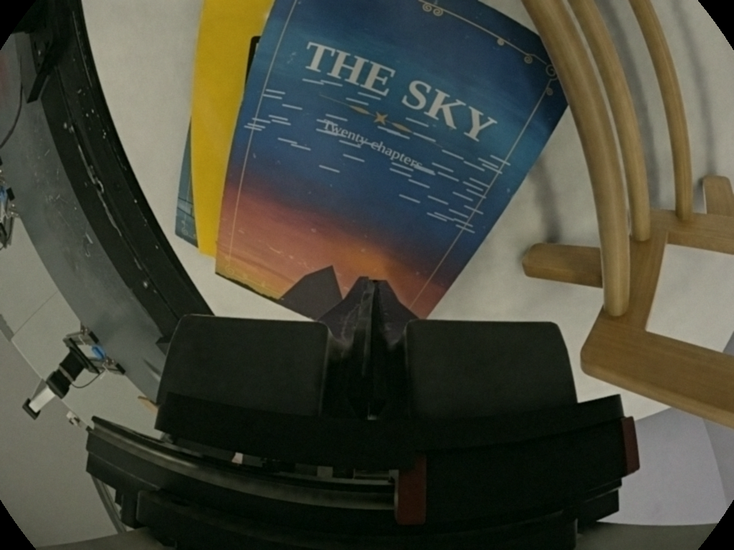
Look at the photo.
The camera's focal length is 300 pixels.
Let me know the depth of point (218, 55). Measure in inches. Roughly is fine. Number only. 5
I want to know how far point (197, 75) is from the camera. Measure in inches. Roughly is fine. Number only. 6
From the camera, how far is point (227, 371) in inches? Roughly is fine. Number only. 1
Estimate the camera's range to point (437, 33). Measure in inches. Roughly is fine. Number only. 4
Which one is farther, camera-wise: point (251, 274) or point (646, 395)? point (251, 274)
